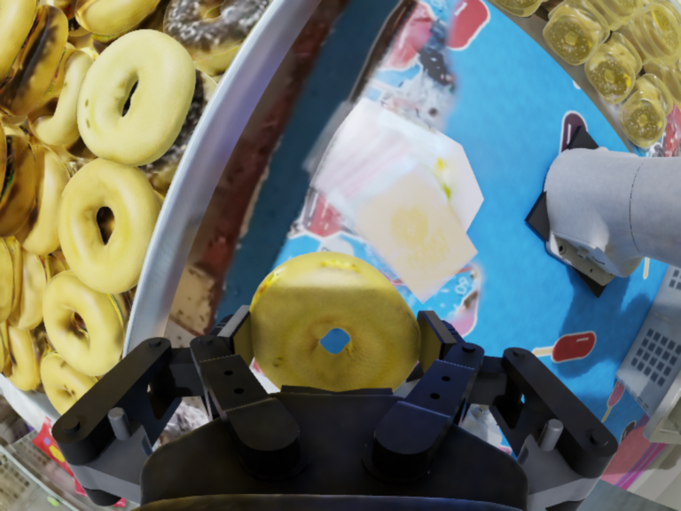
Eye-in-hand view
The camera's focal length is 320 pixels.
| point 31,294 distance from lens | 150 millimeters |
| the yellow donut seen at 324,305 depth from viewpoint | 125 millimeters |
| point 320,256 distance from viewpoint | 129 millimeters |
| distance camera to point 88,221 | 149 millimeters |
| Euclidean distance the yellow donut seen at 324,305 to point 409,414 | 70 millimeters |
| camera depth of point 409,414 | 59 millimeters |
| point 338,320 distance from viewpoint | 129 millimeters |
